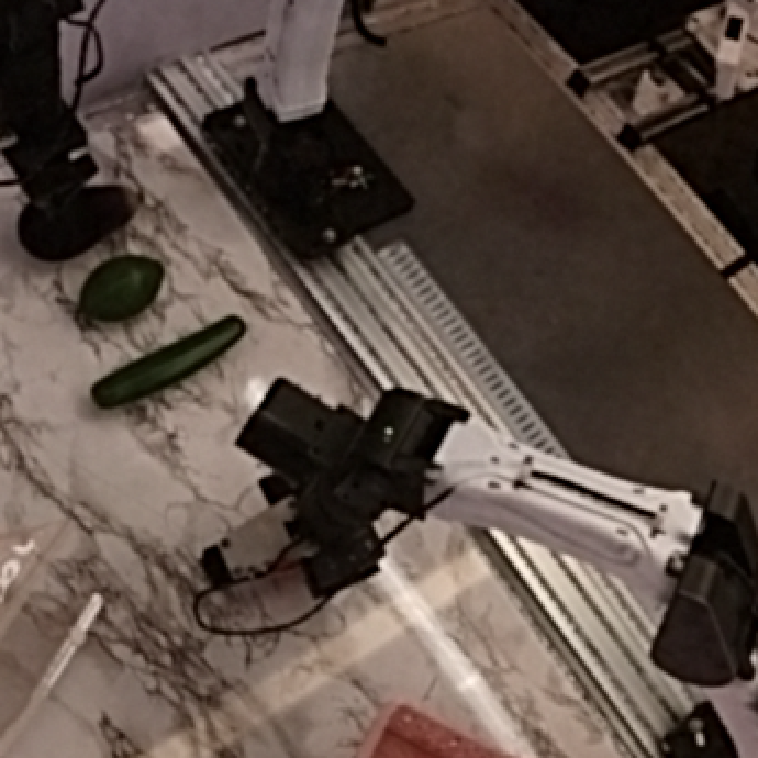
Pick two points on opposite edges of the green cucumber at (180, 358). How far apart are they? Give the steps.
True span ≈ 16.6 cm
Edge pixels: (94, 402), (245, 327)
Apparent span = √((245 − 94)² + (402 − 327)²) = 169 px
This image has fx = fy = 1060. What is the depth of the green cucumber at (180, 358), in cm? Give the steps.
Distance from the camera = focal length × true span ÷ apparent span = 1060 × 16.6 ÷ 169 = 104.1 cm
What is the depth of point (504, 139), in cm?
125.9
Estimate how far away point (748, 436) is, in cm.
114.9
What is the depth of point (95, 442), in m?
0.97
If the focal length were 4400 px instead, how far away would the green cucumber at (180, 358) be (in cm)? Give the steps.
Distance from the camera = focal length × true span ÷ apparent span = 4400 × 16.6 ÷ 169 = 432.2 cm
